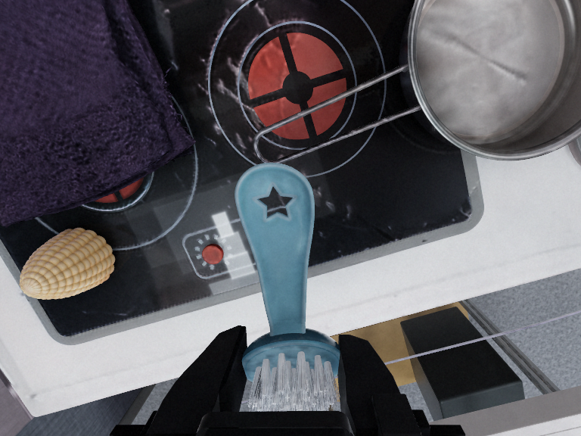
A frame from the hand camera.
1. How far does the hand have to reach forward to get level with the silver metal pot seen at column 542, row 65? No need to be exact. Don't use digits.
Six centimetres.
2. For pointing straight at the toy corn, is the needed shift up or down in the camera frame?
Up.
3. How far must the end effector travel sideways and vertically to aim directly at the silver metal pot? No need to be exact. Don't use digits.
Thirteen centimetres right and twelve centimetres up.
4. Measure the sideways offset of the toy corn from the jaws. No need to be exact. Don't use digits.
Twelve centimetres left.
